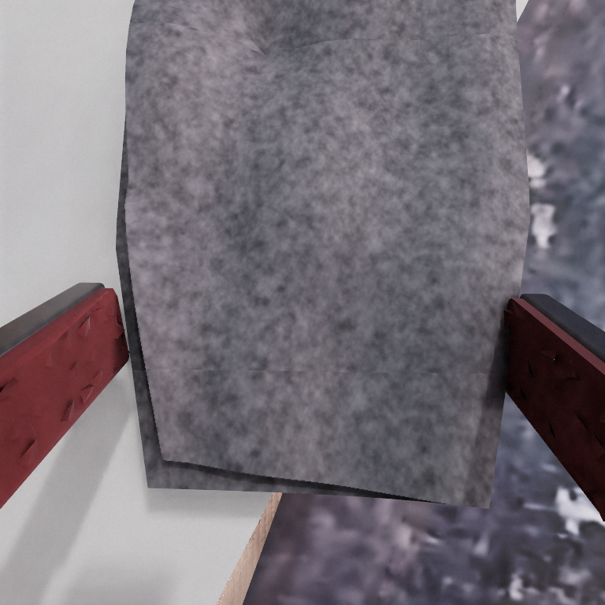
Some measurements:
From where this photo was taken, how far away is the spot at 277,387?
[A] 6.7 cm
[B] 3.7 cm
A
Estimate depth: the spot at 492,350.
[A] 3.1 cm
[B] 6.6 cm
B
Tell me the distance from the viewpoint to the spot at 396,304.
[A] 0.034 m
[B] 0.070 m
B
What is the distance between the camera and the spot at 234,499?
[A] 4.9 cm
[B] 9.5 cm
B
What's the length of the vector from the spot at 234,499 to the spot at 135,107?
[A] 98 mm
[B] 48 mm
A
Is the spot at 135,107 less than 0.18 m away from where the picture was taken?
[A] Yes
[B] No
A
